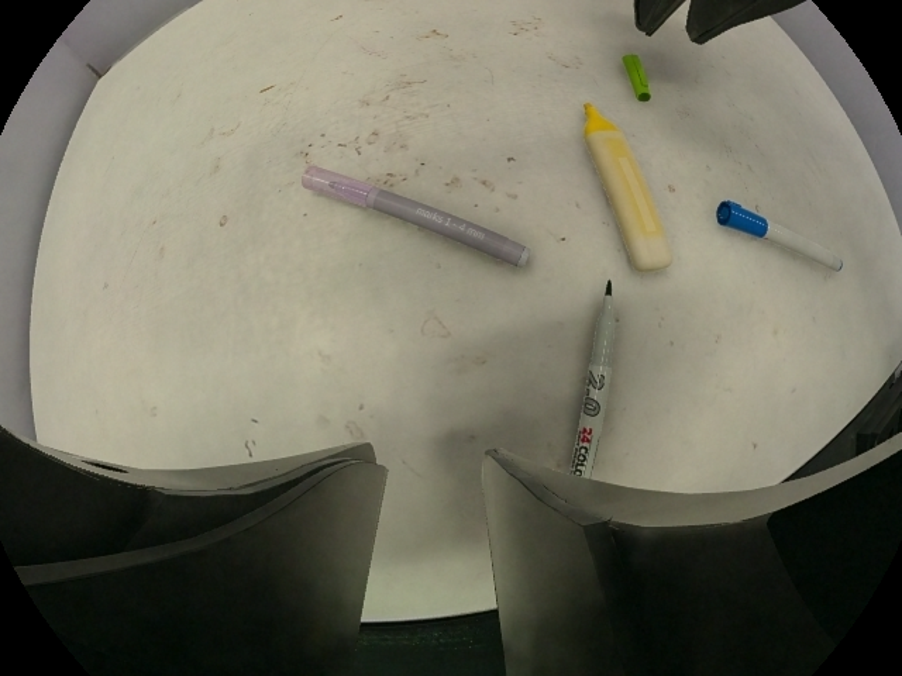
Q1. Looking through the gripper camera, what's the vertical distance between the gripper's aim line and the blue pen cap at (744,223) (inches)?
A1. 2.3 inches up

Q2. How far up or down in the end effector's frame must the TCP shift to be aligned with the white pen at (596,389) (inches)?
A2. 0.7 inches down

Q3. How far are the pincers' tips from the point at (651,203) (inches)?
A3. ~5.9 inches

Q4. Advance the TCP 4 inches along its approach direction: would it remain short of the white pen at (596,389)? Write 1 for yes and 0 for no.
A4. 0

